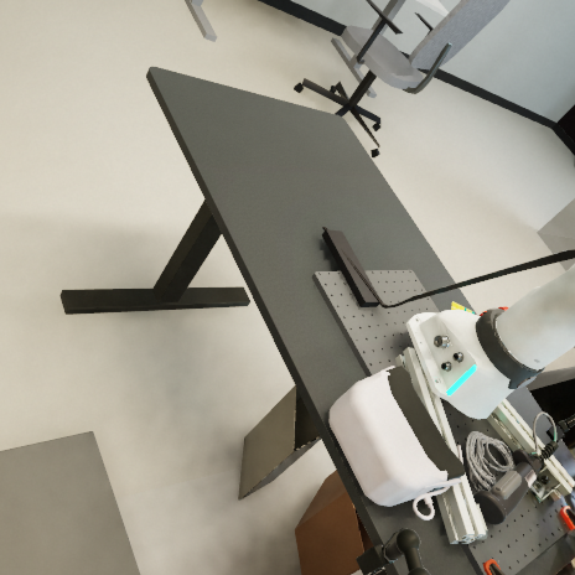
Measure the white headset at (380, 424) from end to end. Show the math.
Physical size: about 19.5 cm
Endpoints: (353, 385), (431, 496)
Size in the image = sqrt((431 - 353)^2 + (496 - 385)^2) = 136 px
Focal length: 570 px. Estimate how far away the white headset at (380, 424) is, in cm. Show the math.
Depth = focal length * physical size / size in the image = 570 * 19.5 / 136 = 81.7 cm
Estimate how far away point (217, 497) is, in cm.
149.4
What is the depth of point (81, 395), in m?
1.455
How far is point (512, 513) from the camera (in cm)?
96.4
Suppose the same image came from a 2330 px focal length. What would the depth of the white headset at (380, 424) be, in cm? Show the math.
Depth = focal length * physical size / size in the image = 2330 * 19.5 / 136 = 334.1 cm
